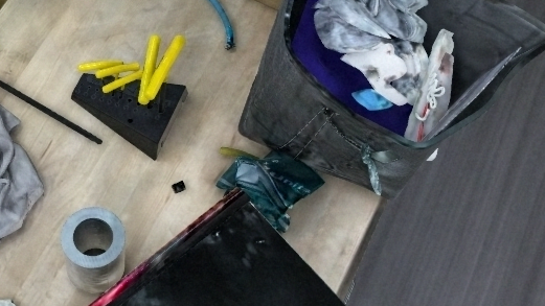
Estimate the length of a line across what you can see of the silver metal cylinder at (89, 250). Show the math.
Actual span: about 9.7 cm
Endpoints: (63, 250), (125, 250)
Span in the image = 125 - 63 = 62 px
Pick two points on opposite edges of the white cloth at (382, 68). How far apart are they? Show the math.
Actual span: about 6.2 cm
Endpoints: (370, 83), (395, 55)
Span in the image = sqrt((395 - 370)^2 + (83 - 55)^2) = 38 px
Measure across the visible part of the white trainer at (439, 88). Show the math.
Actual span: about 5.3 cm
Endpoints: (421, 82), (450, 92)
Span in the image = sqrt((450 - 421)^2 + (92 - 82)^2) = 31 px
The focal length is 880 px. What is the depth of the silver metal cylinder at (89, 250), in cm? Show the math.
Depth = focal length * actual span / span in the image = 880 * 9.7 / 62 = 137.7 cm
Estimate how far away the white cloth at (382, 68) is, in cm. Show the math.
Depth = focal length * actual span / span in the image = 880 * 6.2 / 38 = 143.6 cm
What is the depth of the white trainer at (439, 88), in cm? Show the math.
Depth = focal length * actual span / span in the image = 880 * 5.3 / 31 = 150.5 cm
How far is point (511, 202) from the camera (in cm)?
263.0
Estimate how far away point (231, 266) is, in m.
1.244
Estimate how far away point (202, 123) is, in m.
1.648
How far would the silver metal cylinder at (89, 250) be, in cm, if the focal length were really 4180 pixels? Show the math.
Depth = focal length * actual span / span in the image = 4180 * 9.7 / 62 = 654.0 cm
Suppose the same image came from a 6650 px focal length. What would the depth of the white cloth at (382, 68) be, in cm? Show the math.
Depth = focal length * actual span / span in the image = 6650 * 6.2 / 38 = 1085.0 cm
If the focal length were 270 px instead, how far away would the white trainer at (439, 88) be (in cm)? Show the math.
Depth = focal length * actual span / span in the image = 270 * 5.3 / 31 = 46.2 cm
